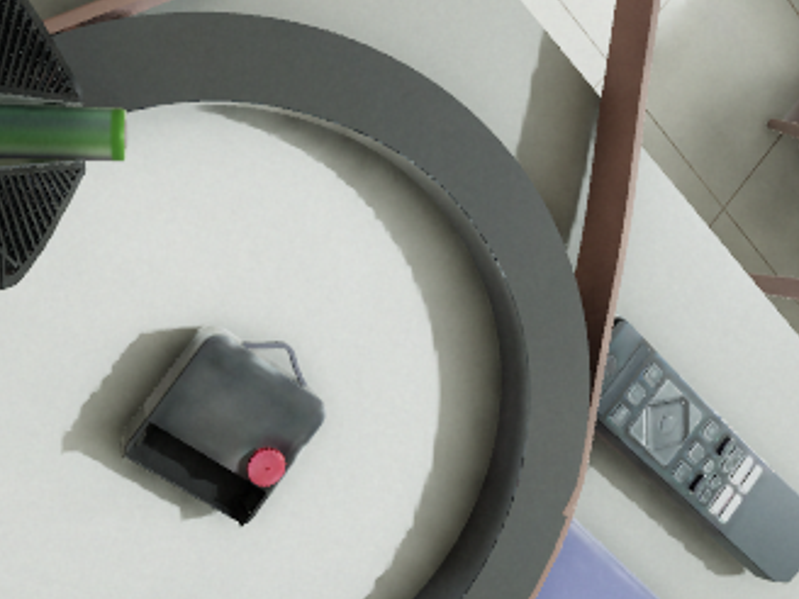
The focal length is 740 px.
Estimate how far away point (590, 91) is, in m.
0.340
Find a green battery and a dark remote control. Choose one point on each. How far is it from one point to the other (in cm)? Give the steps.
Green battery: at (59, 130), depth ≈ 18.4 cm
Dark remote control: at (714, 480), depth ≈ 36.8 cm
Difference in the image plane ≈ 29.3 cm
Depth difference = 36.8 - 18.4 = 18.4 cm
Total distance = √(difference in the image plane² + depth difference²) = √(29.3² + 18.4²) = 34.6 cm
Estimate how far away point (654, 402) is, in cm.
35.0
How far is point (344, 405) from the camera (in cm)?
30.2
